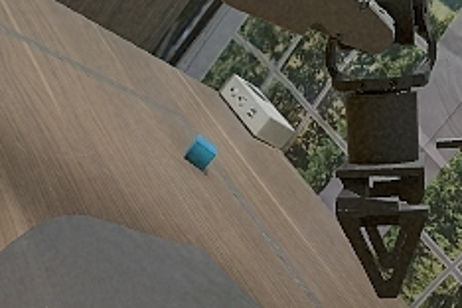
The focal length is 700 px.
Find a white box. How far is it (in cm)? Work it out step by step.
Location: (261, 113)
Edges: (227, 80), (284, 145)
Size in pixels = sqrt((284 - 227)**2 + (145 - 80)**2) = 86 px
Actual size ~ 15.7 cm
Distance from the camera = focal length * actual size / size in pixels = 700 * 15.7 / 86 = 127.8 cm
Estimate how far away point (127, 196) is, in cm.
64.9
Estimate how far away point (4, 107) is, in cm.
62.2
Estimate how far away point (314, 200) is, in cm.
111.4
